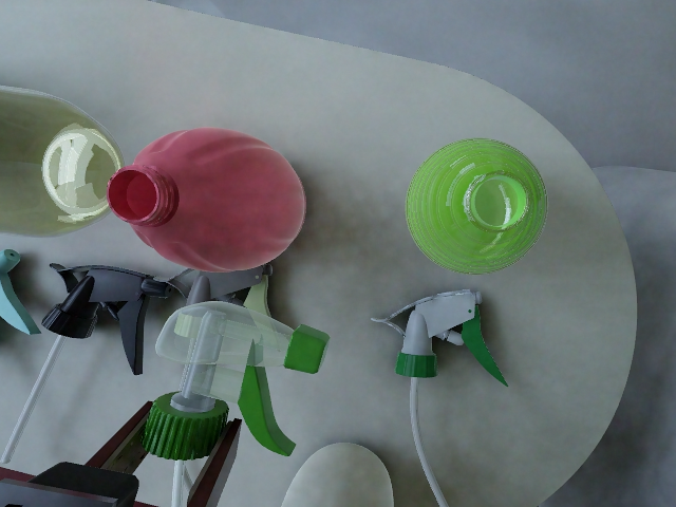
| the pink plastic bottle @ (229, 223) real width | 9.1 centimeters |
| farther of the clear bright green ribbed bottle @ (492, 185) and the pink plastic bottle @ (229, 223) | The clear bright green ribbed bottle |
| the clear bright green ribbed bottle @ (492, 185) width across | 7.7 centimeters |
